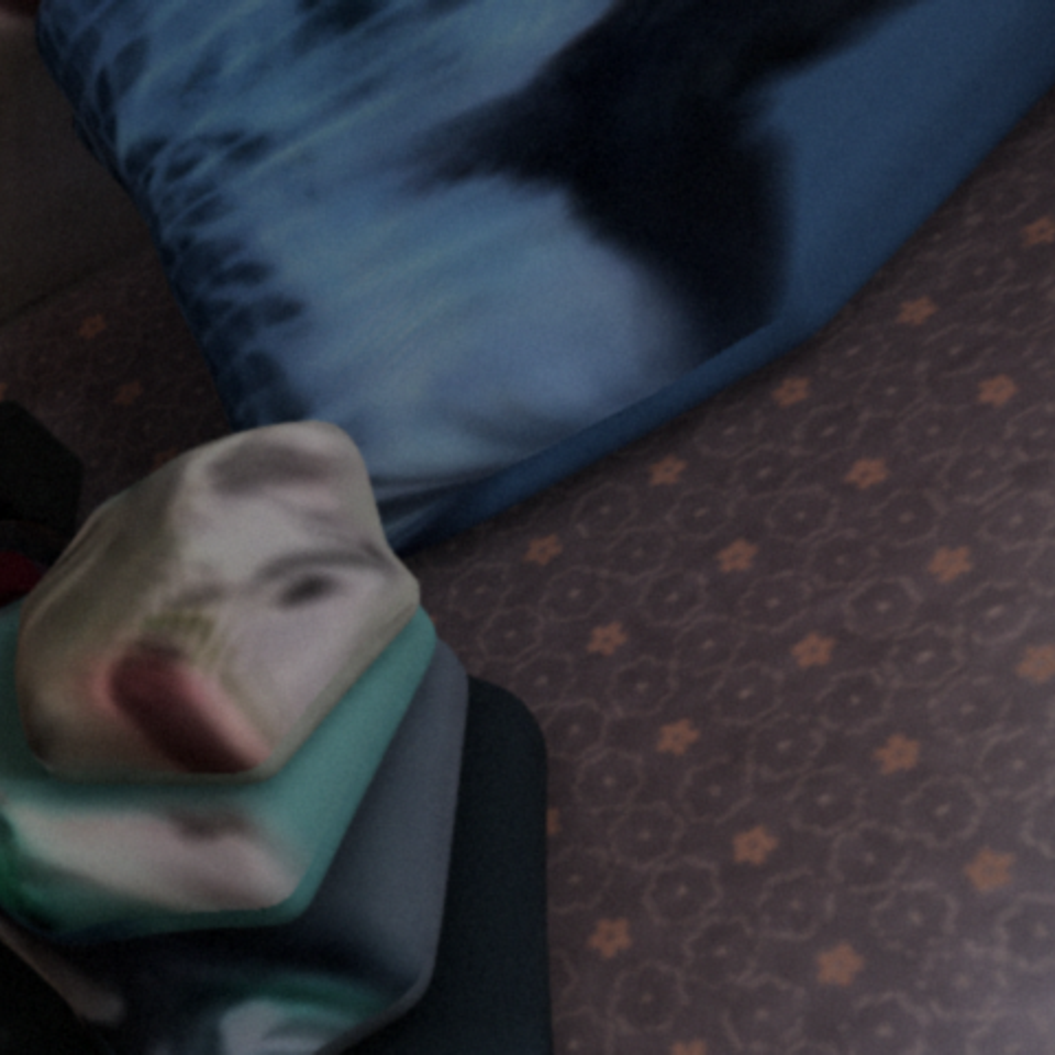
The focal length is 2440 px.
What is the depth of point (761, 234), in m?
1.566
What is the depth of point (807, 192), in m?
1.571
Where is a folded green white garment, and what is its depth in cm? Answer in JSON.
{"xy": [121, 884], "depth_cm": 131.2}
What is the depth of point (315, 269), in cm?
163.0
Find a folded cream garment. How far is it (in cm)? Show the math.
Pixel: (192, 550)
Edge pixels: (19, 719), (384, 536)
Apparent size = √((384 - 19)² + (719 - 536)²) = 408 px
Real size ≈ 22.8 cm
Depth = focal length × real size / apparent size = 2440 × 22.8 / 408 = 136.4 cm
